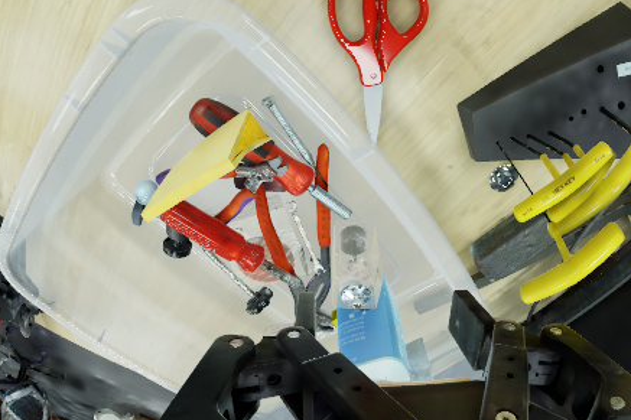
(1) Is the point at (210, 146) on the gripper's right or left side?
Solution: Left.
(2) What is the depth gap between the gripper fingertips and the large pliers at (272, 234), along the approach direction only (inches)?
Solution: About 7 inches.
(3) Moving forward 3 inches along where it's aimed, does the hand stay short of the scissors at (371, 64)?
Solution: Yes.
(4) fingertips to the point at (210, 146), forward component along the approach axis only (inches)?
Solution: About 3 inches.
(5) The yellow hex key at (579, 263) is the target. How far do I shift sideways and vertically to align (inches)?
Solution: Right 5 inches; up 1 inch.
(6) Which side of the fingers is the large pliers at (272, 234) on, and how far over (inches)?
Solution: Left 3 inches.
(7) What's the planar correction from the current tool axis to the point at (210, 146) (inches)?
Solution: You'd move 4 inches left and 3 inches up.
